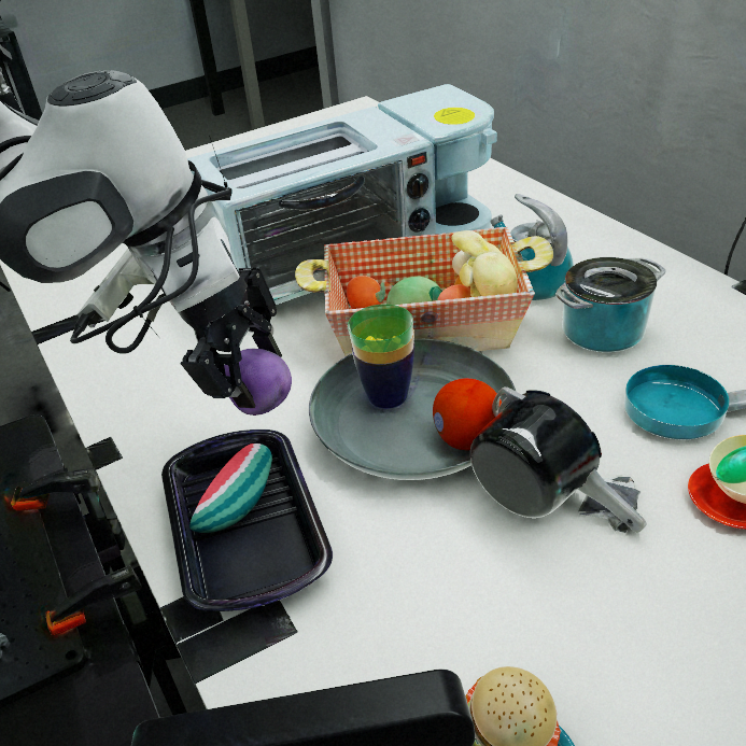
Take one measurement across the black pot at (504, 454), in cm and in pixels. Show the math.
True size ≈ 10.5 cm
Edges: (555, 510), (569, 407)
Apparent size = sqrt((569 - 555)^2 + (510 - 407)^2) = 104 px
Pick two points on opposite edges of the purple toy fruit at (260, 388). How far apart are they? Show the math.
True size ≈ 7.2 cm
Edges: (254, 415), (270, 352)
Apparent size = sqrt((270 - 254)^2 + (415 - 352)^2) = 65 px
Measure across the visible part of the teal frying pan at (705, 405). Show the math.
True size ≈ 11.7 cm
Edges: (625, 393), (729, 411)
Apparent size = sqrt((729 - 625)^2 + (411 - 393)^2) = 106 px
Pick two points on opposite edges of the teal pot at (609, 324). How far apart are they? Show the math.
True size ≈ 10.6 cm
Edges: (563, 315), (647, 322)
Apparent size = sqrt((647 - 563)^2 + (322 - 315)^2) = 84 px
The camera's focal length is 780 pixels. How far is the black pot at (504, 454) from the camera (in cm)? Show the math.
Depth = focal length * true size / apparent size = 780 * 10.5 / 104 = 78.8 cm
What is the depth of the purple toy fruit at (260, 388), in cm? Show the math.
Depth = focal length * true size / apparent size = 780 * 7.2 / 65 = 86.4 cm
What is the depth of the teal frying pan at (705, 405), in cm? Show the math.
Depth = focal length * true size / apparent size = 780 * 11.7 / 106 = 86.1 cm
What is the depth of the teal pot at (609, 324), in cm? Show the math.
Depth = focal length * true size / apparent size = 780 * 10.6 / 84 = 98.4 cm
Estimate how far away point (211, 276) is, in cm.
66.7
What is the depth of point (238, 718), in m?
0.396
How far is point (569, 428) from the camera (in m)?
0.781
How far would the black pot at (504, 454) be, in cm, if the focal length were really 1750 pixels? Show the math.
Depth = focal length * true size / apparent size = 1750 * 10.5 / 104 = 176.7 cm
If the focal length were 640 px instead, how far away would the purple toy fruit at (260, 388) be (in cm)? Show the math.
Depth = focal length * true size / apparent size = 640 * 7.2 / 65 = 70.9 cm
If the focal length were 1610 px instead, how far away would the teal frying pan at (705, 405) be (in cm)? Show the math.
Depth = focal length * true size / apparent size = 1610 * 11.7 / 106 = 177.7 cm
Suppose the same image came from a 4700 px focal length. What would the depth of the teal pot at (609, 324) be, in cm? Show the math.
Depth = focal length * true size / apparent size = 4700 * 10.6 / 84 = 593.1 cm
